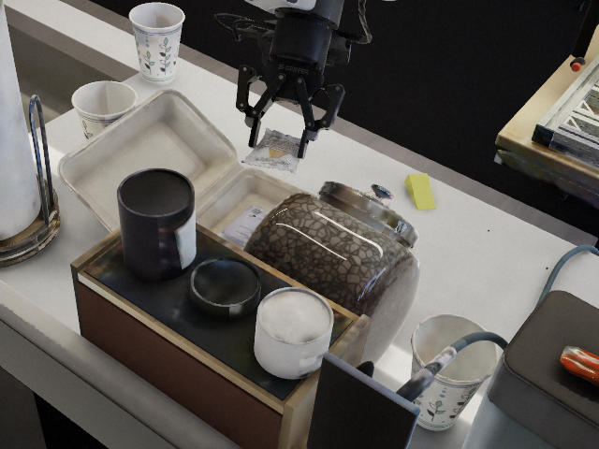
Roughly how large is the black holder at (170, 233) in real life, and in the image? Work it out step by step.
True span ≈ 10.5 cm
Opposite edges: (156, 168), (156, 281)
Span in the image = 281 - 168 = 113 px
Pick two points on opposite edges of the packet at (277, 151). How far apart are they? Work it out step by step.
True span ≈ 6.4 cm
Opposite edges: (256, 145), (300, 158)
Span in the image = √((300 - 256)² + (158 - 145)²) = 46 px
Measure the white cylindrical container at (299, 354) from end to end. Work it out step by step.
True span ≈ 7.8 cm
Opposite edges: (286, 378), (299, 287)
Span in the image = √((299 - 286)² + (378 - 287)²) = 92 px
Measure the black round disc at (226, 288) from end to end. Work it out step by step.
True span ≈ 6.4 cm
Opposite edges: (190, 288), (261, 288)
Span in the image = 261 - 190 = 71 px
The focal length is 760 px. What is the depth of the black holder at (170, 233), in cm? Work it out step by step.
Distance = focal length × true span / span in the image = 760 × 10.5 / 113 = 70.6 cm
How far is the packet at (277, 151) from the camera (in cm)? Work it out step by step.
Distance = focal length × true span / span in the image = 760 × 6.4 / 46 = 105.7 cm
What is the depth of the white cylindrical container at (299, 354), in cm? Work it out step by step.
Distance = focal length × true span / span in the image = 760 × 7.8 / 92 = 64.4 cm
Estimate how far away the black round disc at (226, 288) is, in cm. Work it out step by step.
Distance = focal length × true span / span in the image = 760 × 6.4 / 71 = 68.5 cm
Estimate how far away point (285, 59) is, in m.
0.992
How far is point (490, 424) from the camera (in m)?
0.690
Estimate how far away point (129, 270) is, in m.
0.714
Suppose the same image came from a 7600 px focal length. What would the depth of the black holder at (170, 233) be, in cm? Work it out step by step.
Distance = focal length × true span / span in the image = 7600 × 10.5 / 113 = 706.2 cm
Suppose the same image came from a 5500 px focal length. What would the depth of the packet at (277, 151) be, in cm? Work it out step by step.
Distance = focal length × true span / span in the image = 5500 × 6.4 / 46 = 765.2 cm
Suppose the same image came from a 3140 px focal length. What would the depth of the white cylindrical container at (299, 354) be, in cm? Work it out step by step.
Distance = focal length × true span / span in the image = 3140 × 7.8 / 92 = 266.2 cm
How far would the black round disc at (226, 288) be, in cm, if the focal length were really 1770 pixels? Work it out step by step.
Distance = focal length × true span / span in the image = 1770 × 6.4 / 71 = 159.5 cm
